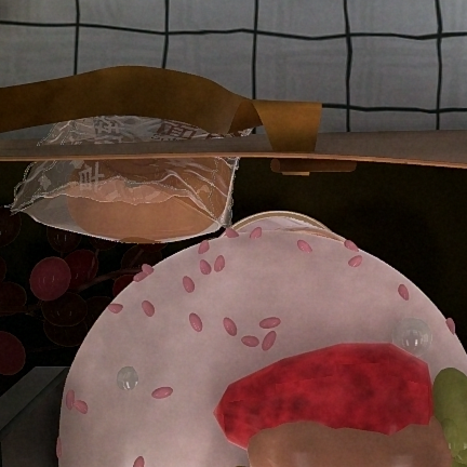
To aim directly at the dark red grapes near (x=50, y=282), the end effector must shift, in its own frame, down.
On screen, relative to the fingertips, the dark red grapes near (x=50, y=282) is higher.
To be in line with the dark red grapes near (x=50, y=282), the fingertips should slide 13.3 centimetres to the left.
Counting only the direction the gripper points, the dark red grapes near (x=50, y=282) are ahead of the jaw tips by 30.3 centimetres.
